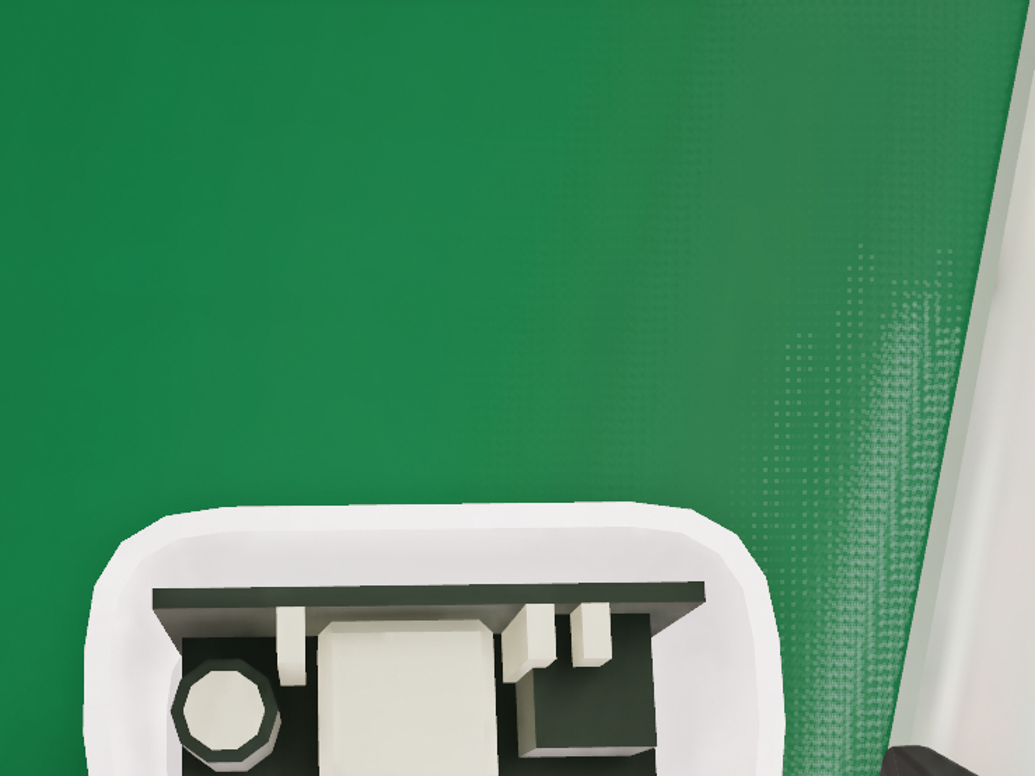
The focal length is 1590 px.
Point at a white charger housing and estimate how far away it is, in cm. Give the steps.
Position in the image: (258, 713)
Edge pixels: (84, 694), (782, 684)
Span in the image = √((782 − 84)² + (694 − 684)²) = 698 px
Actual span ≈ 4.9 cm
Depth = focal length × actual span / span in the image = 1590 × 4.9 / 698 = 11.2 cm
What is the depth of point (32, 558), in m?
0.16
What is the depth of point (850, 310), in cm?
16.5
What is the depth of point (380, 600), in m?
0.12
